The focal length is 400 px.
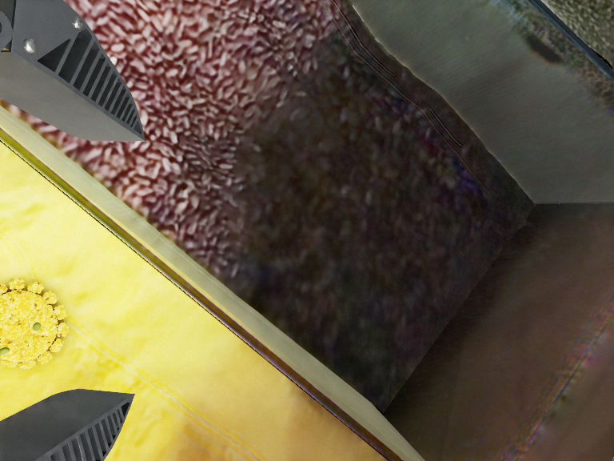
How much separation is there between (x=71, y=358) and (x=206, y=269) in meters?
0.122

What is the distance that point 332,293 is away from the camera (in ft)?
1.325

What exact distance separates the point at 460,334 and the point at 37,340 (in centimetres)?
37.4

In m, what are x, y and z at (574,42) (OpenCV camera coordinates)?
(0.187, -0.131, 0.281)

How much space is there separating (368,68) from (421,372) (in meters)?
0.321

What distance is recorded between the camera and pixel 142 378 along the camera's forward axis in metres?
0.297

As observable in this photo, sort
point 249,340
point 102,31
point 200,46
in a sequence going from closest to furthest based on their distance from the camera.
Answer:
1. point 249,340
2. point 102,31
3. point 200,46

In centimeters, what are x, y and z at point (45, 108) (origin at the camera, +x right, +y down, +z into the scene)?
(-8.4, -3.9, 13.0)

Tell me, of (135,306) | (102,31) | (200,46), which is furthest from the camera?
(200,46)

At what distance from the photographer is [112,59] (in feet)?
1.162

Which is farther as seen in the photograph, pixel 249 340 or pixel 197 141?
pixel 197 141

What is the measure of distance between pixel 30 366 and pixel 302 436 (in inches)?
8.00

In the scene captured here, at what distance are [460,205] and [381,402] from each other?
22.7cm

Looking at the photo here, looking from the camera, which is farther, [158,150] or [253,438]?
[158,150]

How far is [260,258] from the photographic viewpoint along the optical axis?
1.244 feet

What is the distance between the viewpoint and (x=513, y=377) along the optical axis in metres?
0.338

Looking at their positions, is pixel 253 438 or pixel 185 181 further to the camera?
pixel 185 181

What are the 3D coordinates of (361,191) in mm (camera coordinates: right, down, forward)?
(56, -40, 414)

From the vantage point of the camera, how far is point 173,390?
0.297 m

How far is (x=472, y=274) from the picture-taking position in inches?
17.66

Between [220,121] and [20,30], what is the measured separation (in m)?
0.312

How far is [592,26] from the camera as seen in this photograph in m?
0.298

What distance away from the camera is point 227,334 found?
0.957ft
